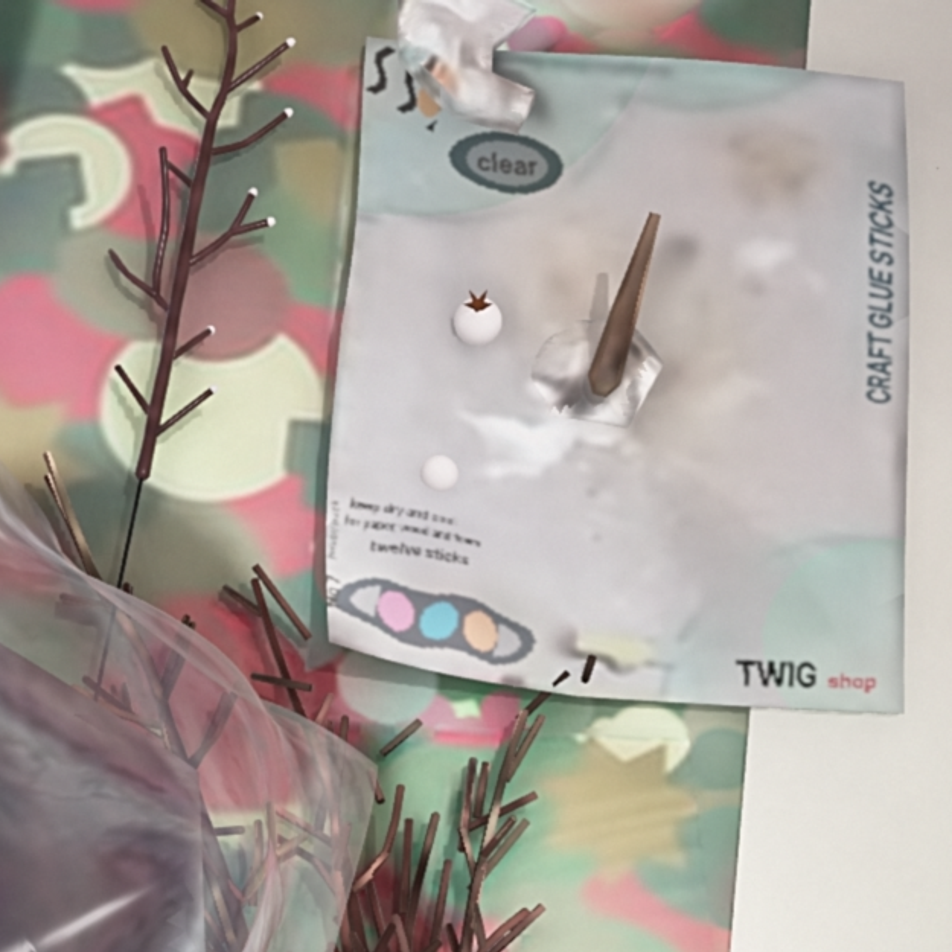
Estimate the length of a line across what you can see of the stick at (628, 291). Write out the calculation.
Real size ≈ 4.8 cm
Edges: (599, 395), (651, 211)
Apparent size = √((651 - 599)² + (395 - 211)²) = 191 px
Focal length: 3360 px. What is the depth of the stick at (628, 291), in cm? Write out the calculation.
Distance from the camera = focal length × real size / apparent size = 3360 × 4.8 / 191 = 84.4 cm
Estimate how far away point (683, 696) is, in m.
0.832
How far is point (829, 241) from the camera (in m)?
0.893
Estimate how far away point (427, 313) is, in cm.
88.9
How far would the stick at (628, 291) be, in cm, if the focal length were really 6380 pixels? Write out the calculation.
Distance from the camera = focal length × real size / apparent size = 6380 × 4.8 / 191 = 160.3 cm
